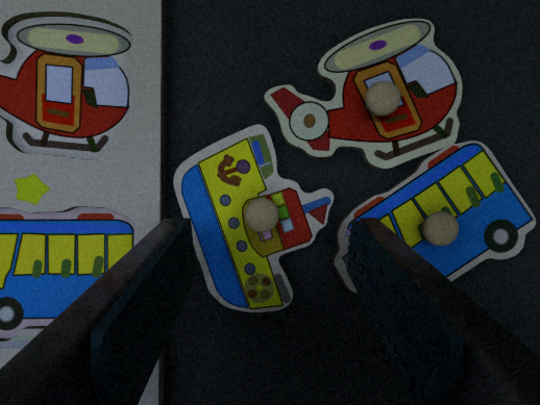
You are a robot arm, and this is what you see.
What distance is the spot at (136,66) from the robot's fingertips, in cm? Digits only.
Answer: 9.6
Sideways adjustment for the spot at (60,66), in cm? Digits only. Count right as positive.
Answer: -8.8
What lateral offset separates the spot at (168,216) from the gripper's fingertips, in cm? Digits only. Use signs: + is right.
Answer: -4.4
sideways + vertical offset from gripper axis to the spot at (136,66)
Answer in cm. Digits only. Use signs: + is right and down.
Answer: -5.6, -5.9
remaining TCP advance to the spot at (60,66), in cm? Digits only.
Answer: 5.2
